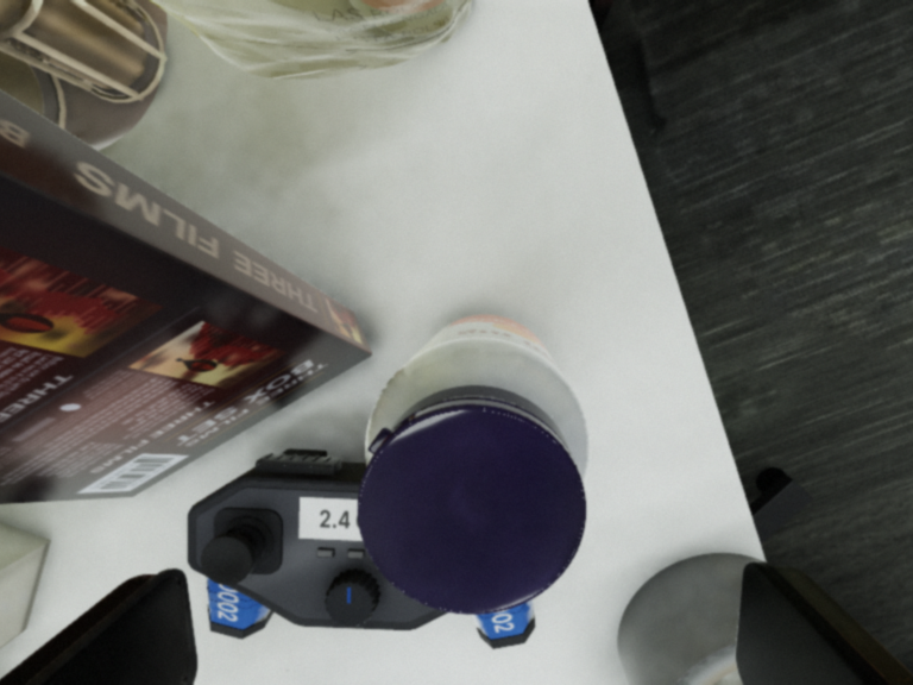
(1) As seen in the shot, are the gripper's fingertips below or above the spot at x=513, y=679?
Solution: Above.
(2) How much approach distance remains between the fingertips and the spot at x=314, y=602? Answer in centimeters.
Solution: About 7.4 cm.
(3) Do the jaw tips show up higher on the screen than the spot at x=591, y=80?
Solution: No.
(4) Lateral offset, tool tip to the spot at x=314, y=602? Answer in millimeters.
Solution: Left 71 mm.
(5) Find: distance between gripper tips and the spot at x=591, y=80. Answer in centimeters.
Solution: About 18.4 cm.
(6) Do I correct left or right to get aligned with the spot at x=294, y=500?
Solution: Left.
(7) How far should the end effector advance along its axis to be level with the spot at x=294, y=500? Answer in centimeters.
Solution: About 7.7 cm.
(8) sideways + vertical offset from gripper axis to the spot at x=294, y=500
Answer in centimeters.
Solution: Left 7.7 cm; down 3.2 cm.
